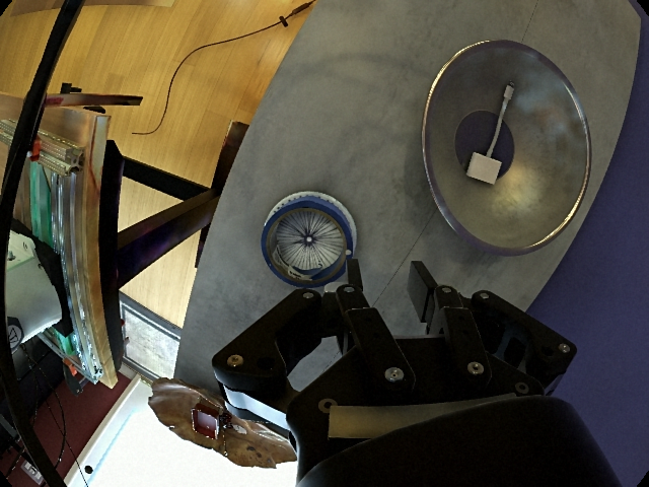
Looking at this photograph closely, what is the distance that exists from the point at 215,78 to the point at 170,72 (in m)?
0.24

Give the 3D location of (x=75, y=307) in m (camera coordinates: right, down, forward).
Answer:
(-0.423, 0.110, 0.317)

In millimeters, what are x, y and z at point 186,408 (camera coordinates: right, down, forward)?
(-278, 331, 428)

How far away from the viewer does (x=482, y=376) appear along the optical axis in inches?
2.44

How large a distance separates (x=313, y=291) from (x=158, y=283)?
145.4 centimetres

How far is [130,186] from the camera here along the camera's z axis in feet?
3.55

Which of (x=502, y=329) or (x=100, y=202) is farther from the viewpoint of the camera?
(x=100, y=202)

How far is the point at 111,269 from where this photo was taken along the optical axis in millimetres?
402

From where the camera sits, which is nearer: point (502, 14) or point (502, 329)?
point (502, 329)

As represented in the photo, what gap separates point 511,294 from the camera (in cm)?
31.2

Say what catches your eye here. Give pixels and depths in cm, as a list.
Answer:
- blue tape (288, 271): 28.5 cm
- white adapter cable (488, 166): 24.6 cm
- red toy wagon (209, 413): 37.3 cm

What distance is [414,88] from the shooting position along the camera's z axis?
0.24m

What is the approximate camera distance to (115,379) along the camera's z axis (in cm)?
46.6

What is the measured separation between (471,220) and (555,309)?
0.22 m

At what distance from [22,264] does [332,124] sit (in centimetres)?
48.9

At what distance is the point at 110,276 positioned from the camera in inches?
15.88

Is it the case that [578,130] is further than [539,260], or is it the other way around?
[539,260]

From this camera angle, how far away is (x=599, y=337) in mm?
192
